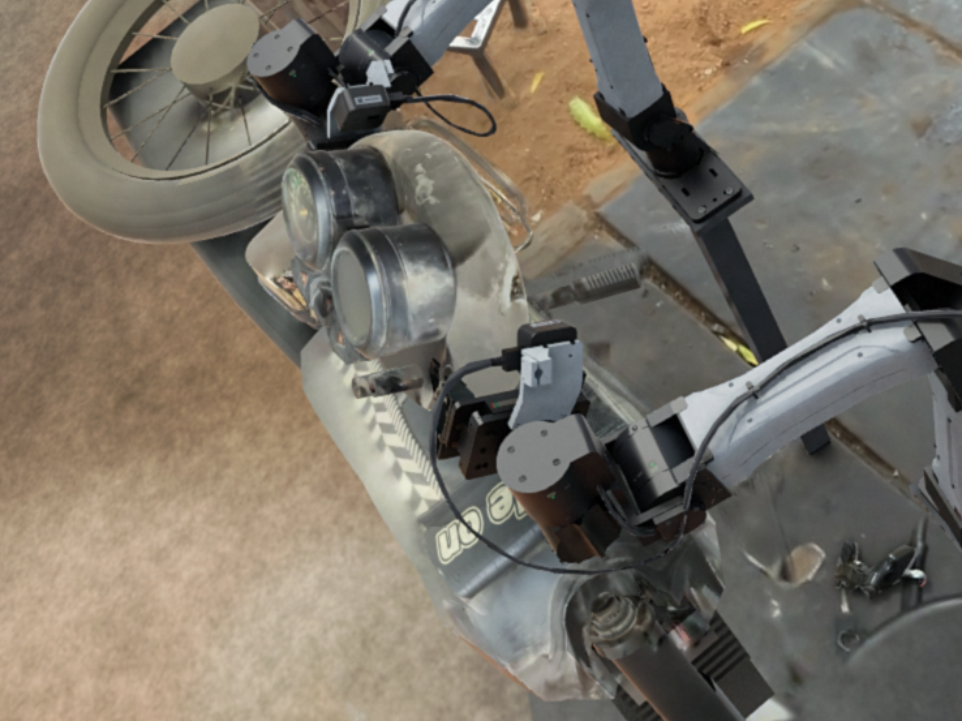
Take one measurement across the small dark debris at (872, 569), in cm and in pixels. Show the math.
Actual span ~ 13.0 cm
Edge pixels: (837, 566), (926, 576)
Apparent span = sqrt((926 - 837)**2 + (576 - 566)**2) = 90 px
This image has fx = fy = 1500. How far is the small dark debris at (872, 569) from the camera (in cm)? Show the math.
Depth = focal length * actual span / apparent span = 1500 * 13.0 / 90 = 216.7 cm
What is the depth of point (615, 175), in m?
2.86
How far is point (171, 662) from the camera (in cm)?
265.3
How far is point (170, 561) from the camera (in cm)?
277.6
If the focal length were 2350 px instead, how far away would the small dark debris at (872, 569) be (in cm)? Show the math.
Depth = focal length * actual span / apparent span = 2350 * 13.0 / 90 = 339.4 cm
